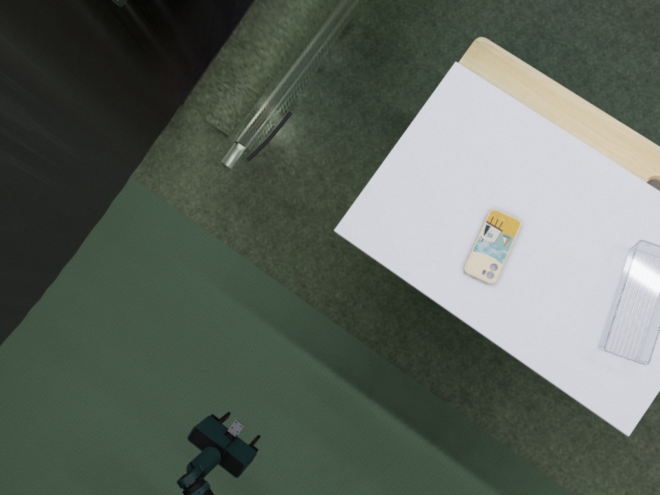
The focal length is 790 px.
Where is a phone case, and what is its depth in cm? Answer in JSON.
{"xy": [496, 236], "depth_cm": 180.2}
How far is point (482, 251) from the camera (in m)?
1.800
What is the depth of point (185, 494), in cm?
170.7
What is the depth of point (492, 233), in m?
1.804
